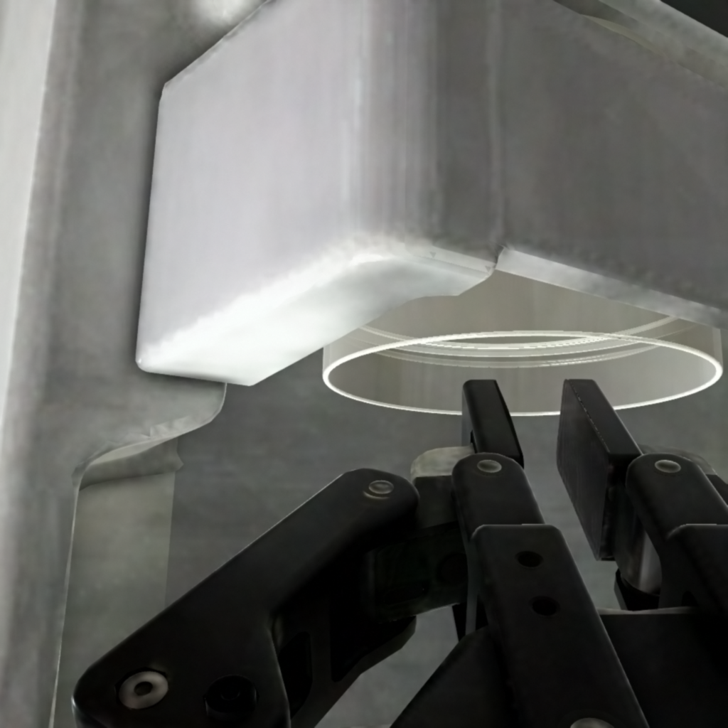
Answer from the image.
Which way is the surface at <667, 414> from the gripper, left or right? right
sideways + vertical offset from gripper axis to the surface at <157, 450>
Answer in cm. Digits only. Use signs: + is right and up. [-8.7, -1.7]
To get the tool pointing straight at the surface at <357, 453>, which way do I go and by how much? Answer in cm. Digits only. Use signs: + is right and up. [-3.8, -3.5]
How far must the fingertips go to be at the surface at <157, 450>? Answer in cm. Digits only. 9.1
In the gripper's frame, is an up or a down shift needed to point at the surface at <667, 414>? down
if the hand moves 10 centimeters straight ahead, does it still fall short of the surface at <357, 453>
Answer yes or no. No
